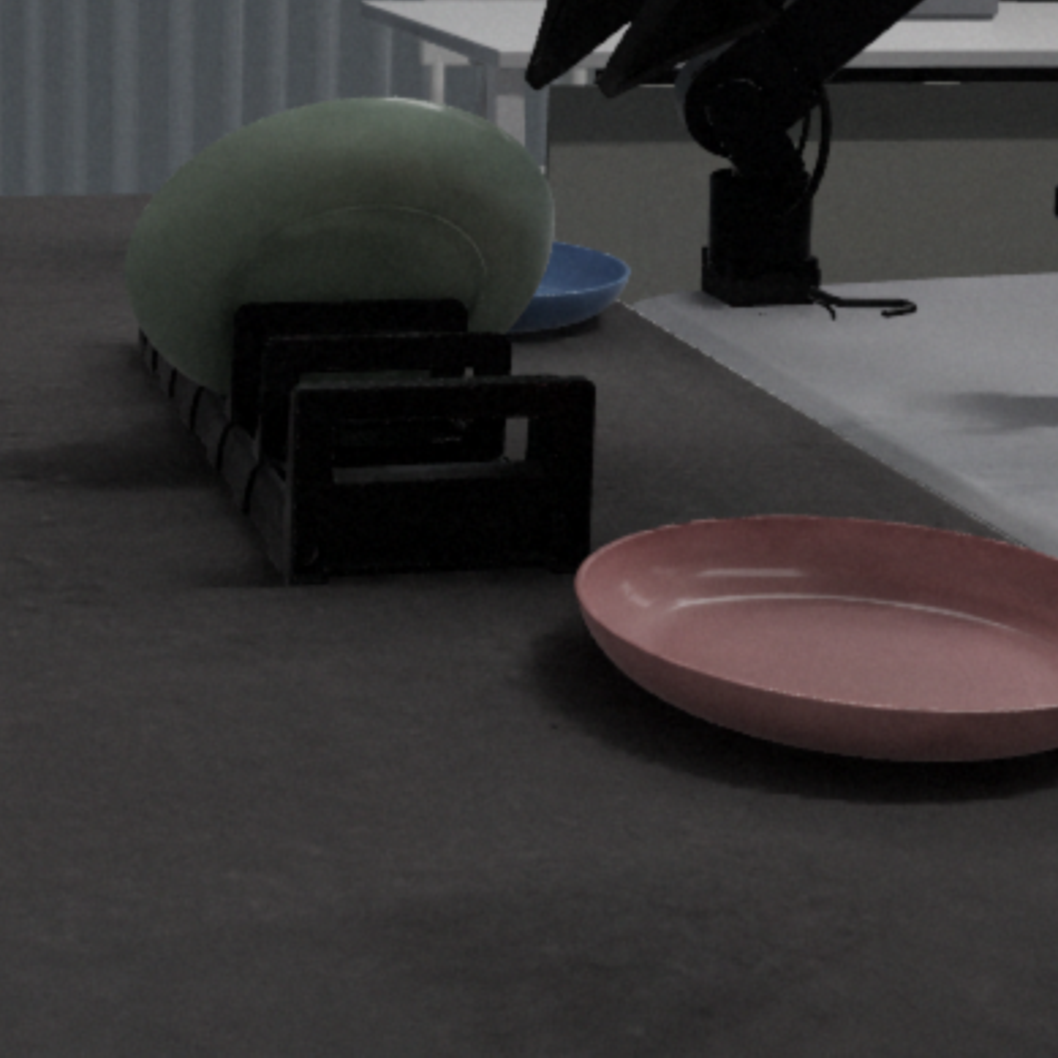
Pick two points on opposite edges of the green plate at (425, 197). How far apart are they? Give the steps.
Physical size ≈ 19.0 cm
Opposite edges: (125, 282), (548, 187)
Apparent size = √((548 − 125)² + (282 − 187)²) = 434 px
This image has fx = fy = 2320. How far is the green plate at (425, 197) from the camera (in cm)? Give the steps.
Distance = focal length × physical size ÷ apparent size = 2320 × 19.0 ÷ 434 = 101.6 cm
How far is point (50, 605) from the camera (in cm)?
86.1
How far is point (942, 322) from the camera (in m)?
1.343
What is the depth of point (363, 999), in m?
0.577
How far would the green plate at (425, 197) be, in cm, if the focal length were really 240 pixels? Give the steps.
Distance = focal length × physical size ÷ apparent size = 240 × 19.0 ÷ 434 = 10.5 cm
